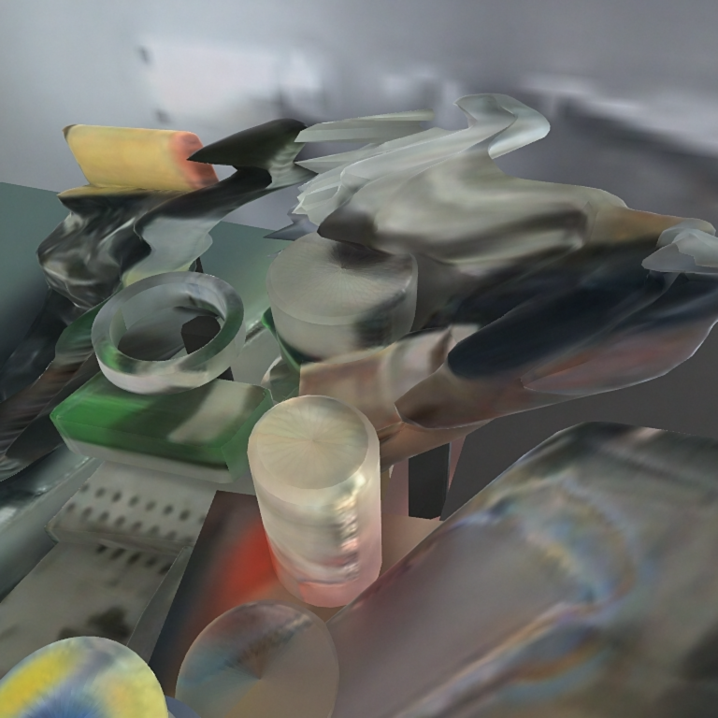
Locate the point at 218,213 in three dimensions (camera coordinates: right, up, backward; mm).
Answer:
(-96, 99, -504)

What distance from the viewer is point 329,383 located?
387mm

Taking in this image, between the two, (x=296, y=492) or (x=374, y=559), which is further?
(x=374, y=559)

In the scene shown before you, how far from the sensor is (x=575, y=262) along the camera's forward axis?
1.403 ft

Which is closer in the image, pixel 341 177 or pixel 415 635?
pixel 415 635

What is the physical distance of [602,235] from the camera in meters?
0.44

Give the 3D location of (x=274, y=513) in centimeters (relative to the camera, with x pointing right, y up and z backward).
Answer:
(-2.4, -4.4, -21.0)

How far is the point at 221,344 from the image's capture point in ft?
1.29

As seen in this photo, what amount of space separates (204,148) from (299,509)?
36.3 cm

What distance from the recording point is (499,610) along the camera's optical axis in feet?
0.68

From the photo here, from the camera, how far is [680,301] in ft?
1.23

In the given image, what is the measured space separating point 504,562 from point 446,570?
0.67 inches

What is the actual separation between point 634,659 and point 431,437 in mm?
197

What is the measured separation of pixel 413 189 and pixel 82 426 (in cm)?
21.7

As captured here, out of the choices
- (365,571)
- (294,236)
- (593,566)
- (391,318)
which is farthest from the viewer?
(294,236)

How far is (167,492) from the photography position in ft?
1.37

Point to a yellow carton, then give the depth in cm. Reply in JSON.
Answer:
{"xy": [159, 155], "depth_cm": 50.5}

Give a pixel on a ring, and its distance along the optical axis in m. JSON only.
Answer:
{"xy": [129, 372], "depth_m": 0.385}

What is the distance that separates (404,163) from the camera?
43.6cm
